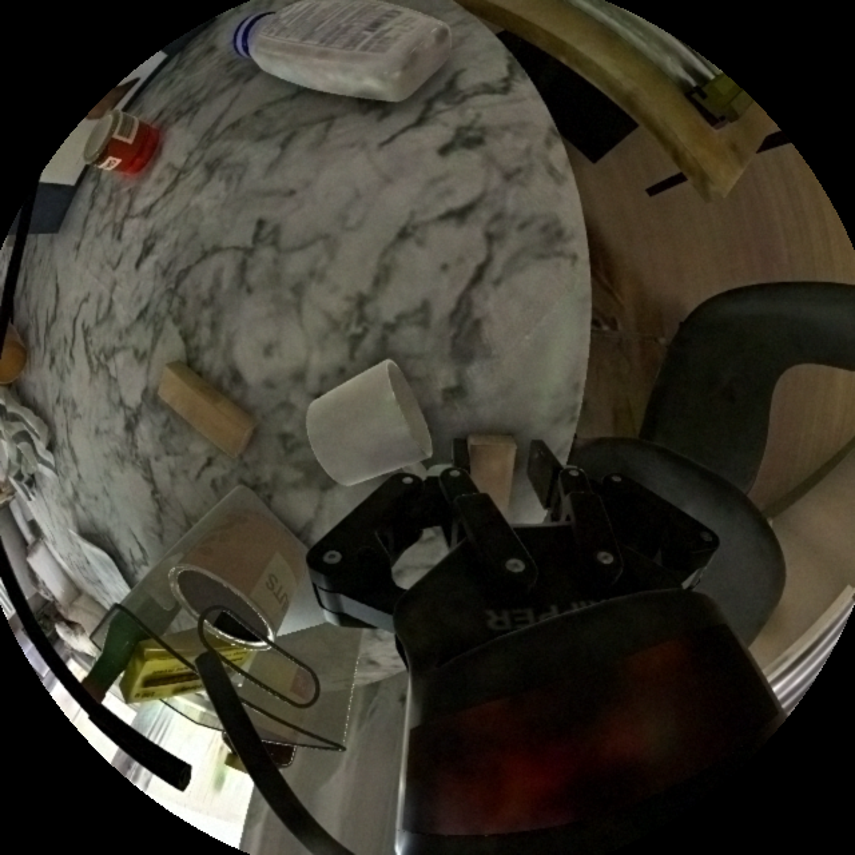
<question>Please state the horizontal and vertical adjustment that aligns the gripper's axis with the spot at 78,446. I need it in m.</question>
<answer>0.427 meters left, 0.016 meters down</answer>
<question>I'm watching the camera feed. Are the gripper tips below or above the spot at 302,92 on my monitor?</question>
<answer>below</answer>
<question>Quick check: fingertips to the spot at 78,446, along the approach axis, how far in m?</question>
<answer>~0.011 meters</answer>
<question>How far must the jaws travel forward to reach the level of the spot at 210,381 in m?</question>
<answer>~0.010 meters</answer>
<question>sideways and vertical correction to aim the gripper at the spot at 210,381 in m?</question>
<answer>0.177 meters left, 0.042 meters up</answer>
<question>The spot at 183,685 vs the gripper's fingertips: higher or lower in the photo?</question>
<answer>lower</answer>
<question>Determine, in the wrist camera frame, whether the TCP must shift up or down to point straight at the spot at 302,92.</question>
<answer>up</answer>
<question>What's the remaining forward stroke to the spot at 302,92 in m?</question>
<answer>~0.012 meters</answer>
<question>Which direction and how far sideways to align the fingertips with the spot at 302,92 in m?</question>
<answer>0.114 meters left</answer>
